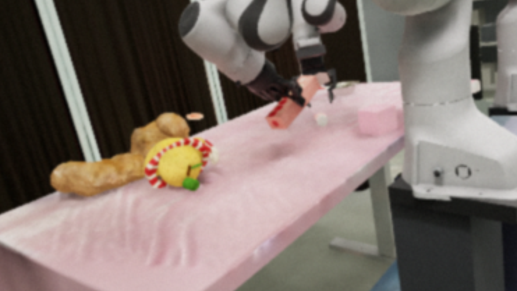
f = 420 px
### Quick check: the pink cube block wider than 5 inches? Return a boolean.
false

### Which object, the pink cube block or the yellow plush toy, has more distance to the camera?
the pink cube block

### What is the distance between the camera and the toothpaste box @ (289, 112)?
38.7 inches

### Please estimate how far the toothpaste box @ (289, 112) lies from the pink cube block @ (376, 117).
9.0 inches

